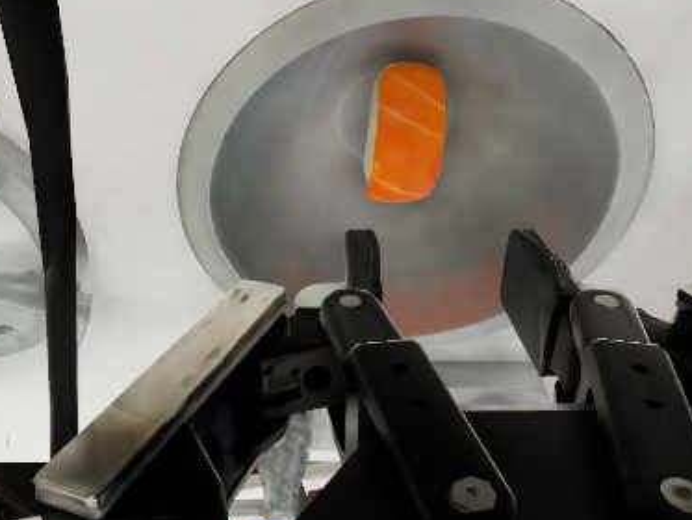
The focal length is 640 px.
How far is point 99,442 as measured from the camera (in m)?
0.083

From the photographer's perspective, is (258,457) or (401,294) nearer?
(258,457)

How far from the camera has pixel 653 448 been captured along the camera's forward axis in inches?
3.31

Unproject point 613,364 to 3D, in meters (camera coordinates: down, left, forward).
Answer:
(0.017, -0.042, 0.101)

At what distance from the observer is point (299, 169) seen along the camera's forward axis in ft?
0.924

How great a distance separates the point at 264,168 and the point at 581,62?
0.418 ft

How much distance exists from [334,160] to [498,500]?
0.740 feet

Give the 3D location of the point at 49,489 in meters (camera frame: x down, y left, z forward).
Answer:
(0.029, 0.037, 0.077)

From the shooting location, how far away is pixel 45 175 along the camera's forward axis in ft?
0.277

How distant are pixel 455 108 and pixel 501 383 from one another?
0.124 meters

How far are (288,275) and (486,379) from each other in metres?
0.103

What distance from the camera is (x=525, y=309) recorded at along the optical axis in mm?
157

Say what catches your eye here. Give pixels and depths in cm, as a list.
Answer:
- salmon sushi toy [422,134]: 24.7 cm

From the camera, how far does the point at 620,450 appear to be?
3.35 inches

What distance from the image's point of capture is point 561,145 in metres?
0.256

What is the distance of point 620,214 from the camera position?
23.8 centimetres

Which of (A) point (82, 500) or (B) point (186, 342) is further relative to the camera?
(B) point (186, 342)

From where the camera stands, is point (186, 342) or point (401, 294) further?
point (401, 294)
